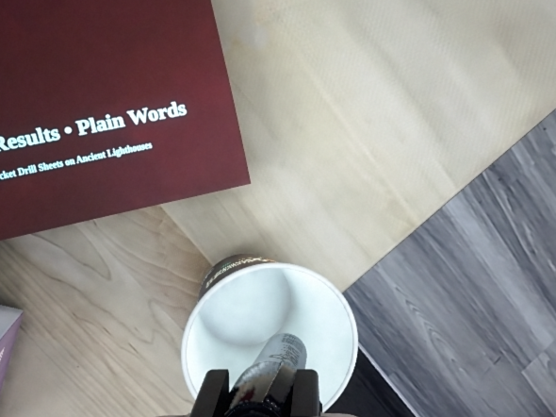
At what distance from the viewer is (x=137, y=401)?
39.3 cm

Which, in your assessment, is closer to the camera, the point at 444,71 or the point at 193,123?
the point at 193,123

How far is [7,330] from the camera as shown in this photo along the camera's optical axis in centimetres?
33.3

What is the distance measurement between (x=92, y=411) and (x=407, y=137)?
11.00 inches

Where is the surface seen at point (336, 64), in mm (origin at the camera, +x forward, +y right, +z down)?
(398, 39, -96)

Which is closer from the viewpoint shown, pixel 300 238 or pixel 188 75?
pixel 188 75

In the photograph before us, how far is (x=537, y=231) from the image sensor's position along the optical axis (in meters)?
1.422

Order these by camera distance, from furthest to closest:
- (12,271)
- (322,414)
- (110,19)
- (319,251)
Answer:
1. (319,251)
2. (12,271)
3. (110,19)
4. (322,414)

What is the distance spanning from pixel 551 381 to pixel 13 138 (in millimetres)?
1499

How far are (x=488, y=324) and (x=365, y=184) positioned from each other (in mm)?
1149

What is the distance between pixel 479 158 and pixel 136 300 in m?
0.258

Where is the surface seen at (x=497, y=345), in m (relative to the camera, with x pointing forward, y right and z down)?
(1.431, 0.542, 0.339)

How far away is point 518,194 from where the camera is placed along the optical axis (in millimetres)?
1402

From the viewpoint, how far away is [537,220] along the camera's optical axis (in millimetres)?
1419

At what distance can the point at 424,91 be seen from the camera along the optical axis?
0.411 meters

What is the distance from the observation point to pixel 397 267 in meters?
1.360

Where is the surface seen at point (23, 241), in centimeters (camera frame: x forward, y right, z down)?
(37.1, -15.6, 2.0)

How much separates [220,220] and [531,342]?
129.7 cm

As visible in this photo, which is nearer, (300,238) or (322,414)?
(322,414)

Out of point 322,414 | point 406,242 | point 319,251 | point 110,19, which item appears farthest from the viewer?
point 406,242

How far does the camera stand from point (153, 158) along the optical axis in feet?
1.128

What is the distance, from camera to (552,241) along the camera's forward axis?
4.701 feet

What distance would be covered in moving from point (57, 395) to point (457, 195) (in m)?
1.147
